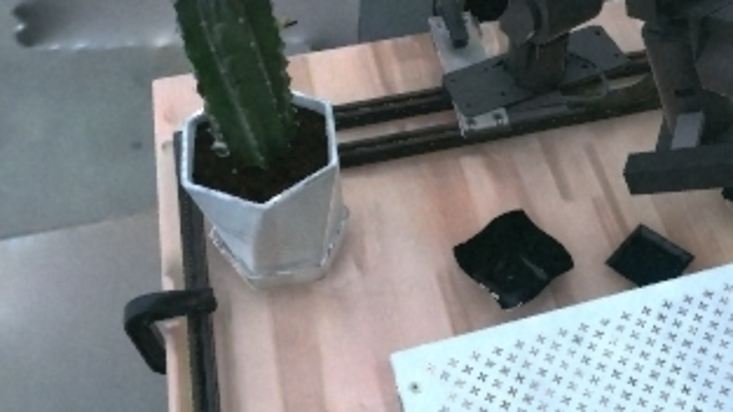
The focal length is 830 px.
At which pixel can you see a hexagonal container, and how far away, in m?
[312, 275], 0.784 m

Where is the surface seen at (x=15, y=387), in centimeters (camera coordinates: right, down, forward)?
(-69.8, 36.4, 171.1)

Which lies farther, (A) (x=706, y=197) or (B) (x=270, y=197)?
(A) (x=706, y=197)

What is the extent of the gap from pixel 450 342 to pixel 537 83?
1.317 ft

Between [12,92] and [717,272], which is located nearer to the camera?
[717,272]

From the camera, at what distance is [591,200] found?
2.717 ft

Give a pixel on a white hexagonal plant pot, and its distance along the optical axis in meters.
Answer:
(242,165), 0.713 meters

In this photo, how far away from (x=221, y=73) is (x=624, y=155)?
449 mm

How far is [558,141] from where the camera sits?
0.879 meters

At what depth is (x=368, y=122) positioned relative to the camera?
2.989 ft

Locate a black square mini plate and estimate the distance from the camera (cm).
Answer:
(659, 265), 77.0 cm

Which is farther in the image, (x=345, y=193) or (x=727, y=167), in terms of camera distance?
(x=345, y=193)

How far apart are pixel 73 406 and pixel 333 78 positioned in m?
1.040

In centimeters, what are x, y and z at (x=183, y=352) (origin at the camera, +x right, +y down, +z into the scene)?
(-16.4, 13.3, 76.5)

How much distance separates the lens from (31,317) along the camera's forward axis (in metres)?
1.809

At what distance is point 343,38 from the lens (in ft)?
7.411

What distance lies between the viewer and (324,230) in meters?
0.754

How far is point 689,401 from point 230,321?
42.2cm

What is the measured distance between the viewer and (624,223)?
2.648 feet

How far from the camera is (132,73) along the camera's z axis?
224.0cm
